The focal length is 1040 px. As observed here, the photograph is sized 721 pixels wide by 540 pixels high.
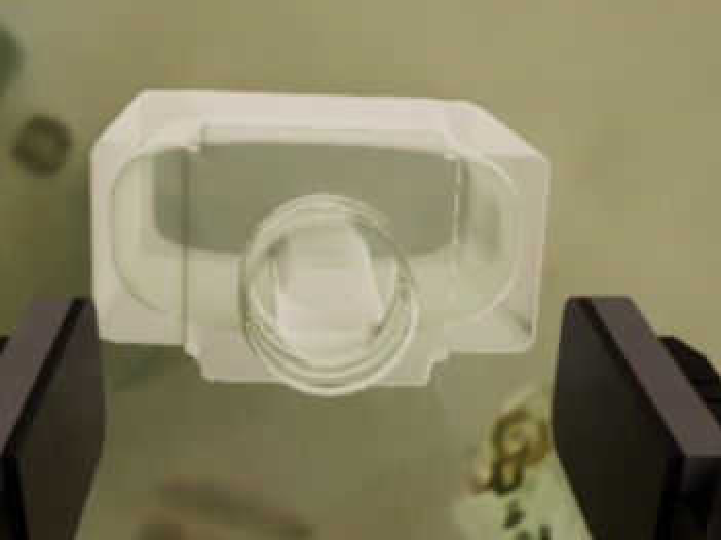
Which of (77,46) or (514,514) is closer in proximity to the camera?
(77,46)

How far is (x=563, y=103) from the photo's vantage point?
0.33 m

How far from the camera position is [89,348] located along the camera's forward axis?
0.404 ft

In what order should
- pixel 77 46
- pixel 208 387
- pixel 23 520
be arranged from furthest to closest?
1. pixel 208 387
2. pixel 77 46
3. pixel 23 520

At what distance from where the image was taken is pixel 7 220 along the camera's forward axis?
0.32m

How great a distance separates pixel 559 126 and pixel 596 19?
3.4 cm

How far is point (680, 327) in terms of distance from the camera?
0.35 metres

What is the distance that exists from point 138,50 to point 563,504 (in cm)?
20.5

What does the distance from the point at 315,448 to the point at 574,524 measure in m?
0.09

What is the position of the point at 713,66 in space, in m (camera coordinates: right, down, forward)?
(0.109, -0.063, 0.330)

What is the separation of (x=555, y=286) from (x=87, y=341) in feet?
0.78

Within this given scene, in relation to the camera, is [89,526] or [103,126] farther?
[89,526]

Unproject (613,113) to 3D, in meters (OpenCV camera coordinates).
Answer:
(0.079, -0.049, 0.330)

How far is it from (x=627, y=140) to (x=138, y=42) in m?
0.15

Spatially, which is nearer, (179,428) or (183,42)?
(183,42)

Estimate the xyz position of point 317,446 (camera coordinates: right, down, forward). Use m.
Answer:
(-0.014, 0.059, 0.346)

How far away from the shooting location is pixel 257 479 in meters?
0.35

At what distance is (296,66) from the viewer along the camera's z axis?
0.32 meters

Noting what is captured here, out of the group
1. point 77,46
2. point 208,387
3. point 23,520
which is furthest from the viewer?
point 208,387

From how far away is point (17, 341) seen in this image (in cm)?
11.2

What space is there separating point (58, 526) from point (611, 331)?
0.211ft

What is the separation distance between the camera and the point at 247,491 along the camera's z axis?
0.35 meters

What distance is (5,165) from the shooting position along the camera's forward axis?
31.9cm
